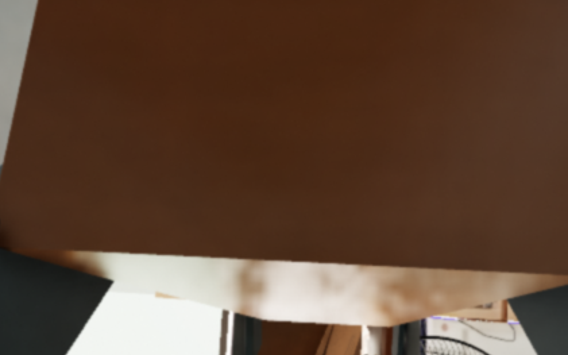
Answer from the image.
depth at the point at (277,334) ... 26.6 cm
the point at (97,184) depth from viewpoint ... 5.0 cm
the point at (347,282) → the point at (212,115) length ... 2.6 cm
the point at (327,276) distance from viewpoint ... 5.4 cm
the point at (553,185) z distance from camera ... 4.5 cm
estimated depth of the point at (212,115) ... 5.1 cm
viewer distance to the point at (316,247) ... 4.6 cm
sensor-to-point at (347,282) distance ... 5.9 cm
